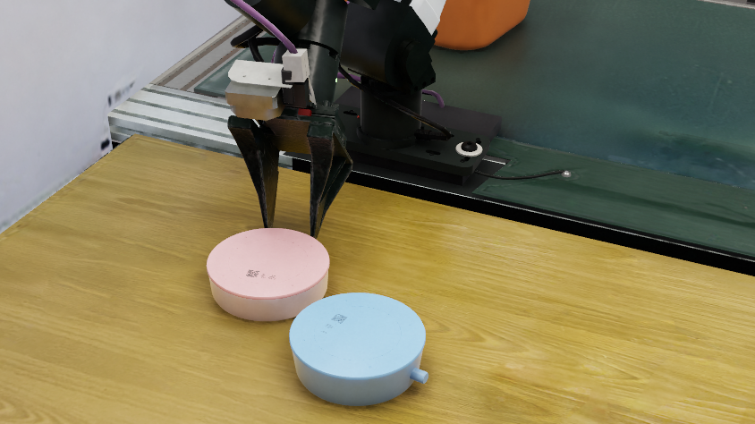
The span of the blue round socket at (343, 365) from edge to edge is 4 inches.
In the real scene, the blue round socket at (343, 365) and the pink round socket at (286, 260) are separated by 6 inches, point to point.
